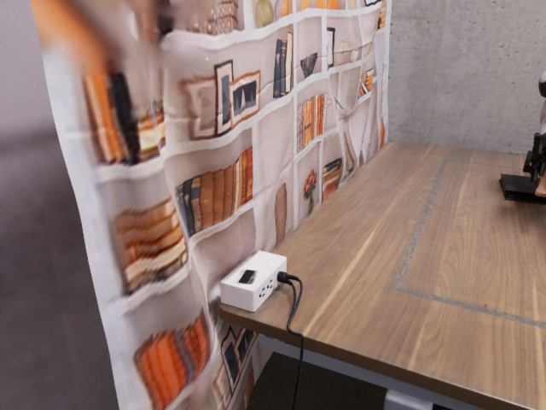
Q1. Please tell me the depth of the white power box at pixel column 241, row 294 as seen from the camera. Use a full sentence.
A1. The white power box at pixel column 241, row 294 appears at a camera distance of 0.79 m.

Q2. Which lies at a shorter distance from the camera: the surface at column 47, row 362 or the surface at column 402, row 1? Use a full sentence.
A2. In the depth comparison of the surface at column 47, row 362 and the surface at column 402, row 1, the closer one is the surface at column 47, row 362.

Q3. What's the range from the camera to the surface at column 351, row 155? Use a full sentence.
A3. The distance from the camera to the surface at column 351, row 155 is 1.49 m.

